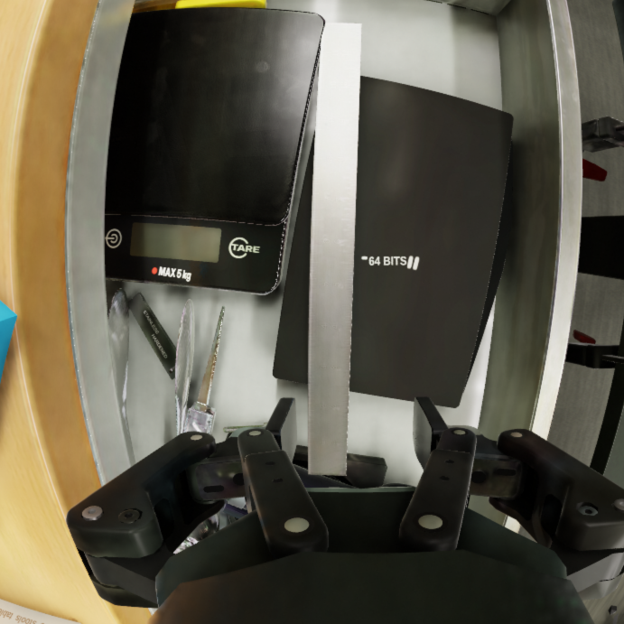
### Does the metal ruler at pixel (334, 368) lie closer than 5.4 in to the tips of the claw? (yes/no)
Yes

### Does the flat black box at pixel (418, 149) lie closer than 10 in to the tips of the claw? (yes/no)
Yes

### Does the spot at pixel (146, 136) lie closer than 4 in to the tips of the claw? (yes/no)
No

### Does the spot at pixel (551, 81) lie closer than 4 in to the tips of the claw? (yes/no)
No

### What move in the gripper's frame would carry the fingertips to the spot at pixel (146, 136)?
5.2 in to the left, then 6.2 in up, then 2.3 in forward

